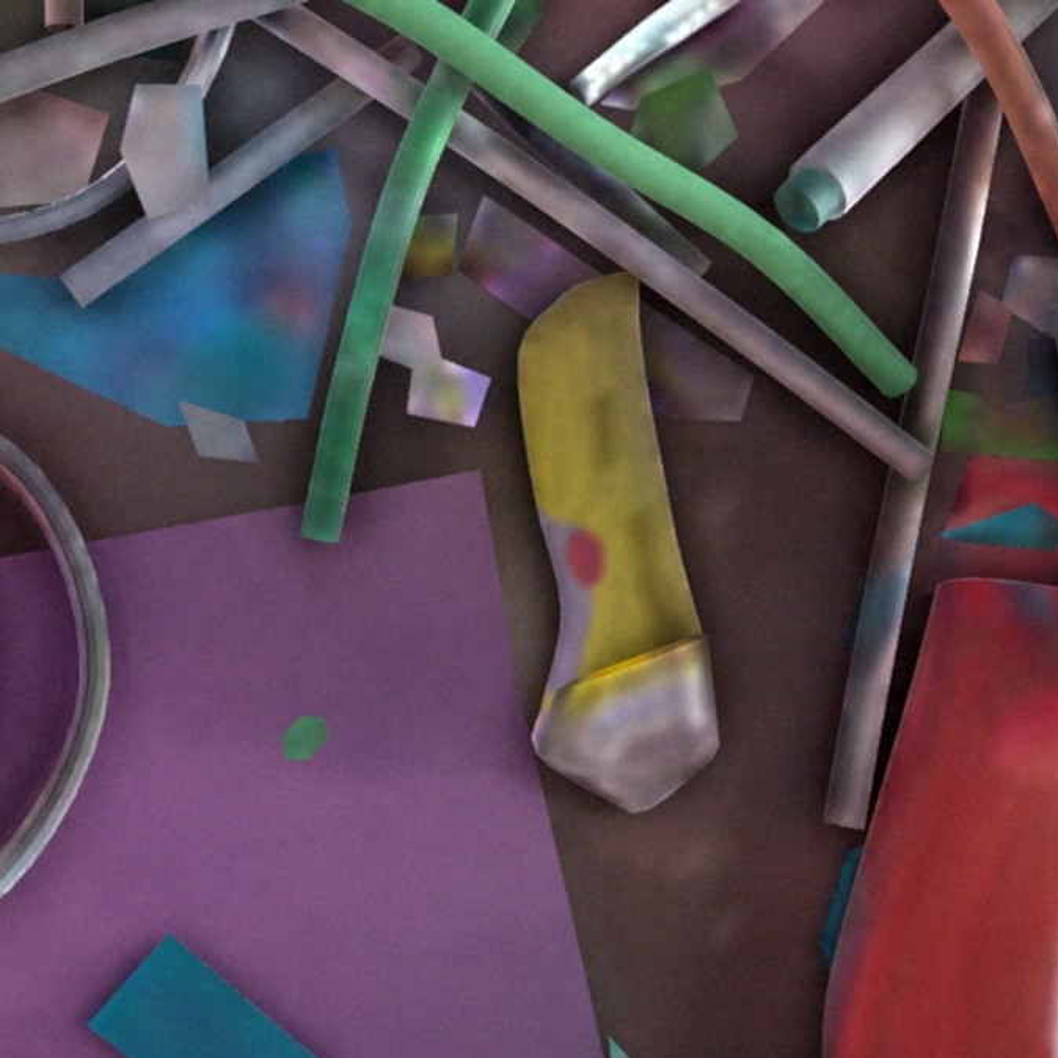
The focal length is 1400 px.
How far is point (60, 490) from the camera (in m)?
0.22
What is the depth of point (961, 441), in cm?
24.0
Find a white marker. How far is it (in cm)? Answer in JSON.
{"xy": [876, 120], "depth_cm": 22.9}
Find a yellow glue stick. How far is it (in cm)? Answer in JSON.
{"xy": [565, 413], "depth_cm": 21.6}
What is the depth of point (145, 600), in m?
0.22
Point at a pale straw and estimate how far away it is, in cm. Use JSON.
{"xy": [779, 355], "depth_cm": 22.3}
